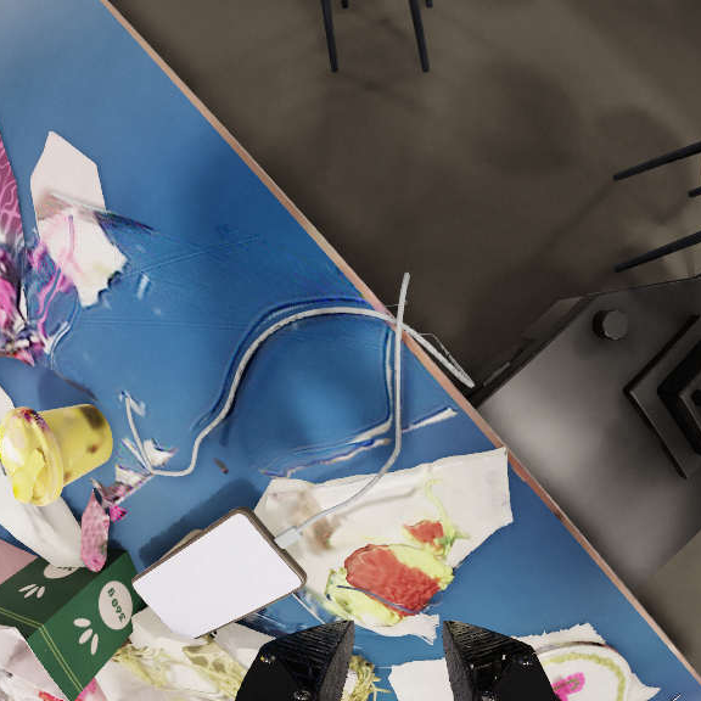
How far does the white charging cable at (x=397, y=388) sit from the gripper fingertips?
Answer:
From the fingertips, the distance to the white charging cable at (x=397, y=388) comes to 14.9 centimetres.
From the wrist camera's point of view, how high or low is the green carton box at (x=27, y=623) relative to the gripper's aim?
Answer:
In the tool frame, the up-or-down offset from the tool line to the green carton box is 7.6 centimetres down.
How far must you still advance to be level with the green carton box?
Answer:
The fingertips would draw level with the green carton box after a forward move of 2.7 centimetres.
